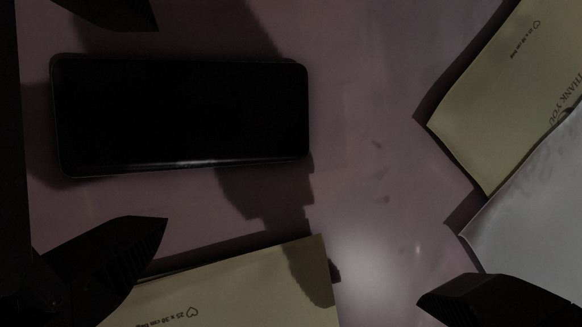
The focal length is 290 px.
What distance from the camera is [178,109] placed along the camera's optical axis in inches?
8.36

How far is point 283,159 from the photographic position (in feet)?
0.771

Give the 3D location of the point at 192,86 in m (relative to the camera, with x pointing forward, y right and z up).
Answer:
(0.213, -0.071, 0.056)

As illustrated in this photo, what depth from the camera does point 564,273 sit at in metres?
0.320

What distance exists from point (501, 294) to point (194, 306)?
201 mm

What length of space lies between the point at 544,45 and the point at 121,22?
352mm

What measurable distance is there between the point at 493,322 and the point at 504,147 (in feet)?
0.718

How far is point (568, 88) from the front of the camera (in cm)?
29.1

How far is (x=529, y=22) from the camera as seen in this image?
271 millimetres

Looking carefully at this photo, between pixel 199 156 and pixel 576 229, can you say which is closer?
pixel 199 156

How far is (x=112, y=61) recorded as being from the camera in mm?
199

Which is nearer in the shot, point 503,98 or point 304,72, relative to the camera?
point 304,72

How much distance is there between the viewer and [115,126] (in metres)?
0.205

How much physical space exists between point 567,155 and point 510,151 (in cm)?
7.1

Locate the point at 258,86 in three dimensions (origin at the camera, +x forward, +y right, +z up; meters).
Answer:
(0.223, -0.025, 0.059)

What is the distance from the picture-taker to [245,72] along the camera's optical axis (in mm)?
220

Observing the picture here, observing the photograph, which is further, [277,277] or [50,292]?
[277,277]
